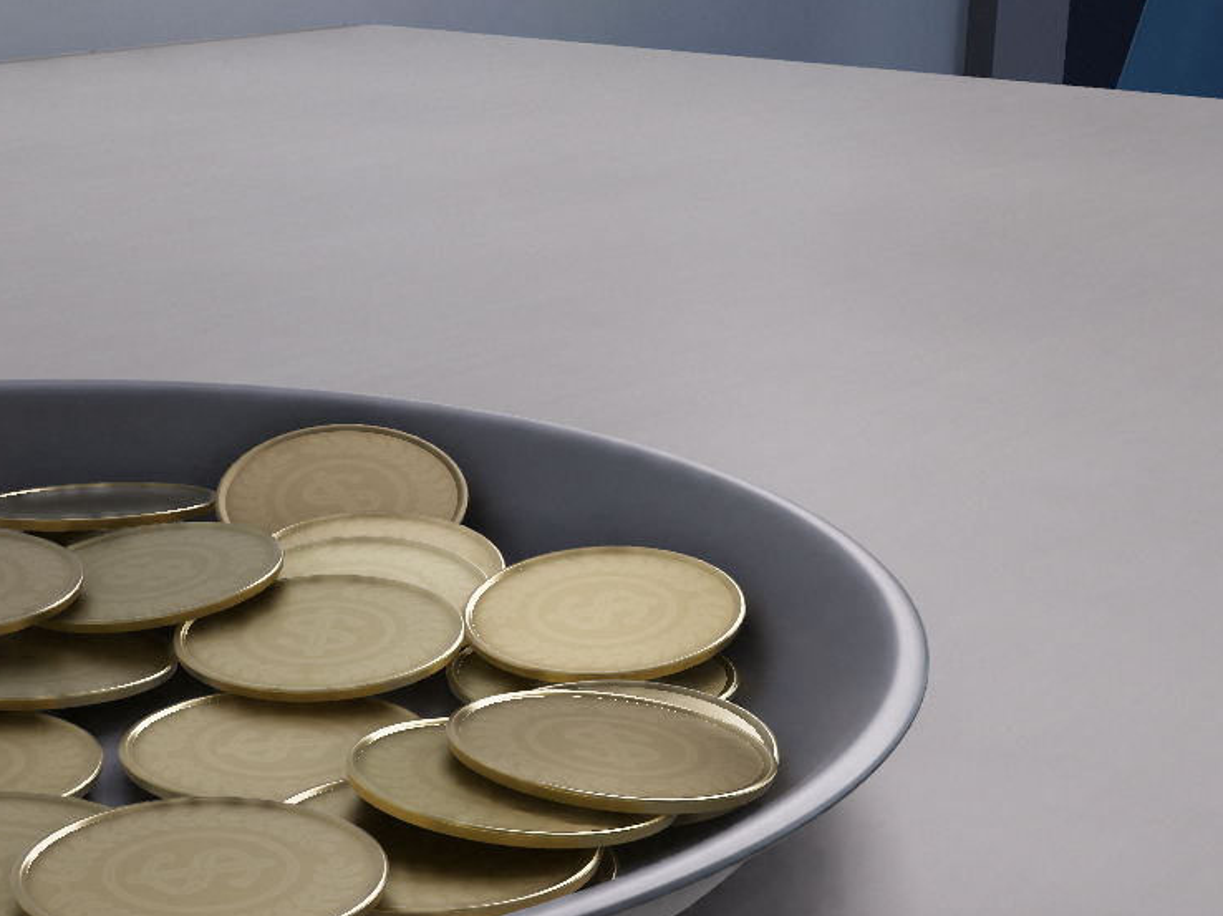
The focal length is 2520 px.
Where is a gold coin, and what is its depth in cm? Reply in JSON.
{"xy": [149, 888], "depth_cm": 22.3}
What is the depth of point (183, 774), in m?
0.26
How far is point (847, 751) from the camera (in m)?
0.23
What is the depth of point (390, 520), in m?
0.33
